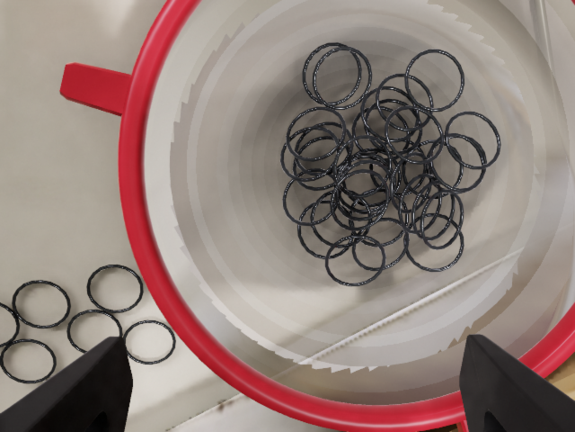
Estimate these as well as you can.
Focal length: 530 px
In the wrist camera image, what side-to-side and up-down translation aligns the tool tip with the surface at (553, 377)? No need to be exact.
right by 7 cm, down by 3 cm
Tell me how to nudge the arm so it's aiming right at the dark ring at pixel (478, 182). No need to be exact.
right by 6 cm, up by 1 cm
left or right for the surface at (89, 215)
left
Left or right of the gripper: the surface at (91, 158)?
left
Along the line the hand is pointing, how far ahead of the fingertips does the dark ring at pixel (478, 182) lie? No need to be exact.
6 cm
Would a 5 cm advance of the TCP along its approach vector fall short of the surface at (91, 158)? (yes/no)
yes
